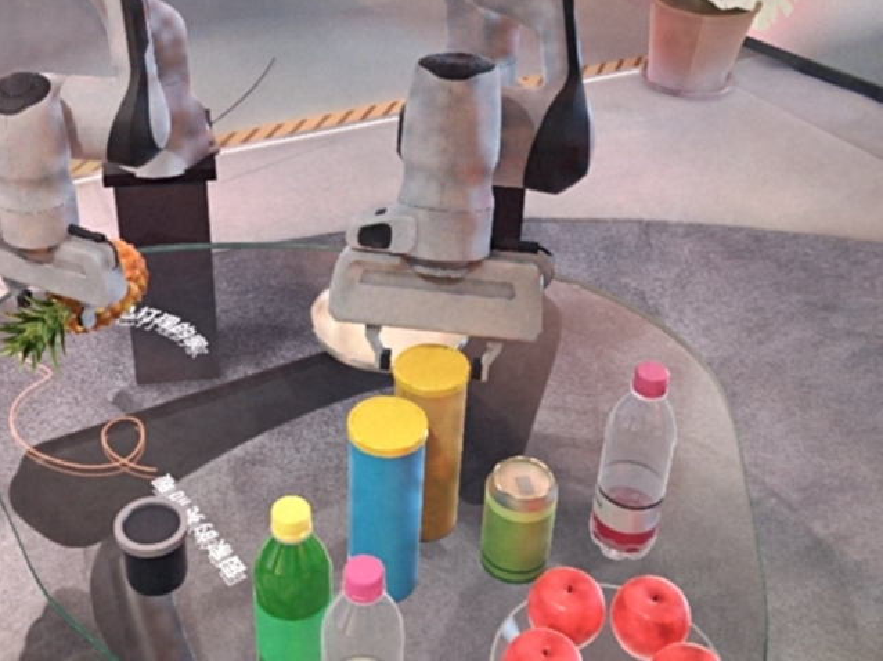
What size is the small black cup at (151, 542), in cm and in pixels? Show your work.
Actual span ≈ 9.3 cm
Opposite edges: (151, 496), (151, 596)
Apparent span = 596 - 496 = 100 px
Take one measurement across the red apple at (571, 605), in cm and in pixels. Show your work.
Actual span ≈ 6.8 cm
Opposite edges: (531, 588), (603, 620)
Apparent span = √((603 - 531)² + (620 - 588)²) = 79 px
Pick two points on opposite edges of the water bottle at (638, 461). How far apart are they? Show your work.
Actual span ≈ 6.2 cm
Opposite edges: (602, 455), (669, 467)
Apparent span = √((669 - 602)² + (467 - 455)²) = 68 px
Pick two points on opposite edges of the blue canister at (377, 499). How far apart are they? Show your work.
Actual span ≈ 6.6 cm
Opposite edges: (348, 499), (422, 499)
Apparent span = 422 - 348 = 74 px
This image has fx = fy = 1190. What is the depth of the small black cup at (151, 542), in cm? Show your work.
Distance = focal length · actual span / apparent span = 1190 · 9.3 / 100 = 110.7 cm
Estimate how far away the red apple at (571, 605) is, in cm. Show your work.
Distance = focal length · actual span / apparent span = 1190 · 6.8 / 79 = 102.4 cm
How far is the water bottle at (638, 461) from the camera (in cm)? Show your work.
Distance = focal length · actual span / apparent span = 1190 · 6.2 / 68 = 108.5 cm
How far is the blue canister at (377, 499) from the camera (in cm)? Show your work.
Distance = focal length · actual span / apparent span = 1190 · 6.6 / 74 = 106.1 cm
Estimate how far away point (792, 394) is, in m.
2.000
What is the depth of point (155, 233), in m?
1.833
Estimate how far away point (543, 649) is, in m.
1.008
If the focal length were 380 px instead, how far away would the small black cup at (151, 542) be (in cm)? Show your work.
Distance = focal length · actual span / apparent span = 380 · 9.3 / 100 = 35.3 cm
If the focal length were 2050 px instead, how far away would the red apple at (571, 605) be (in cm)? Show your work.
Distance = focal length · actual span / apparent span = 2050 · 6.8 / 79 = 176.5 cm
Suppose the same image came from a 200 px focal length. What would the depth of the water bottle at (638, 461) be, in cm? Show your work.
Distance = focal length · actual span / apparent span = 200 · 6.2 / 68 = 18.2 cm
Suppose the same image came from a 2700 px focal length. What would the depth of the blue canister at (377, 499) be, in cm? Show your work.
Distance = focal length · actual span / apparent span = 2700 · 6.6 / 74 = 240.8 cm
